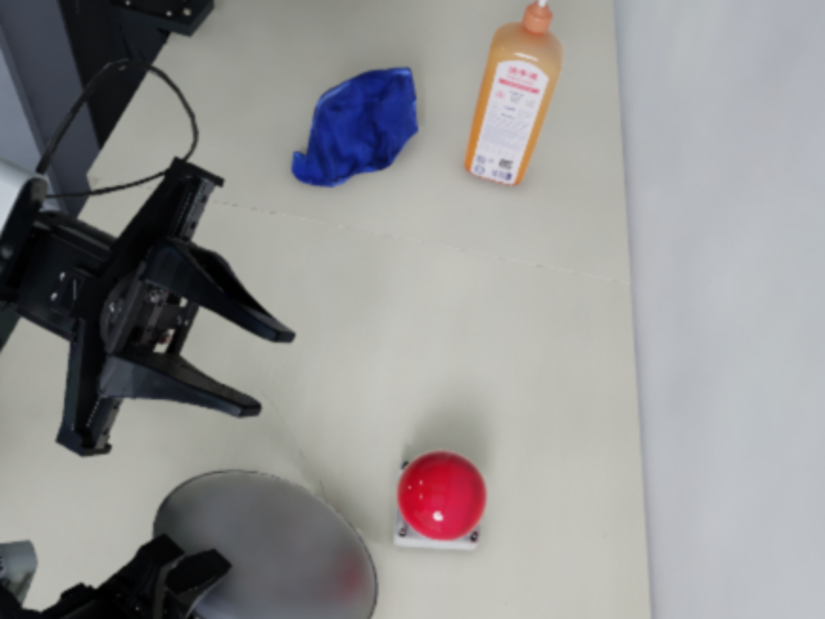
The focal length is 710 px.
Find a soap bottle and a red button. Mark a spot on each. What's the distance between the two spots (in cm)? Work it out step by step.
Soap bottle: pixel (511, 142), depth: about 96.4 cm
Red button: pixel (438, 489), depth: about 66.5 cm
Offset across the image: about 41.8 cm
Depth offset = 96.4 - 66.5 = 29.9 cm
Straight-line distance = sqrt(offset across the image^2 + depth offset^2) = sqrt(41.8^2 + 29.9^2) = 51.4 cm
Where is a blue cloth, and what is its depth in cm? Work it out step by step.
Pixel: (366, 112)
Edge pixels: (338, 84), (369, 171)
Size in the image = sqrt((369 - 338)^2 + (171 - 84)^2) = 92 px
True size: about 11.9 cm
Distance = focal length * true size / size in the image = 710 * 11.9 / 92 = 91.8 cm
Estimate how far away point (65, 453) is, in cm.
68.1
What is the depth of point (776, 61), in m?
0.674
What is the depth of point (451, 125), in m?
1.076
